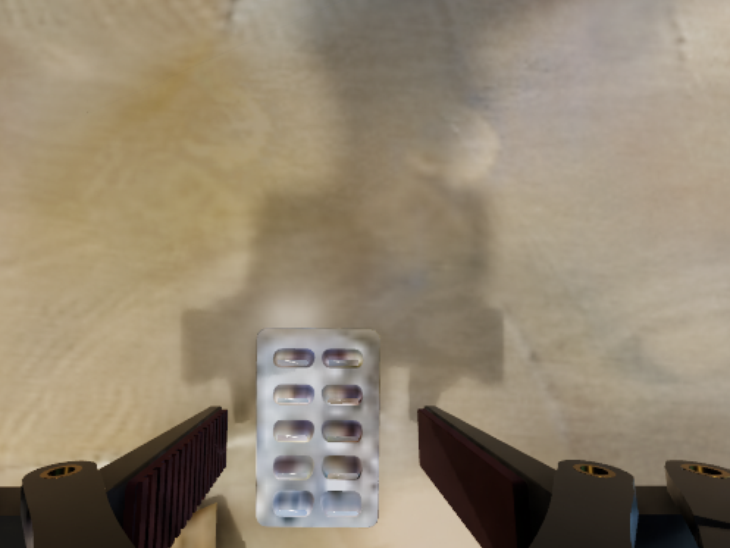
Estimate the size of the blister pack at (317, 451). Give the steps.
Real size ≈ 9.5 cm
Edges: (317, 327), (317, 527)
Size in the image = 527 - 327 = 200 px
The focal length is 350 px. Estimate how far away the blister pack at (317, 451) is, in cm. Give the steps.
Depth = focal length · real size / size in the image = 350 · 9.5 / 200 = 16.6 cm
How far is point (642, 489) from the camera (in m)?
0.065
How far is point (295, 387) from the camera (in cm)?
16.2
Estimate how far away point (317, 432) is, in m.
0.166
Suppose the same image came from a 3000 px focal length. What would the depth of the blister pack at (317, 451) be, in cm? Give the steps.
Depth = focal length · real size / size in the image = 3000 · 9.5 / 200 = 142.5 cm
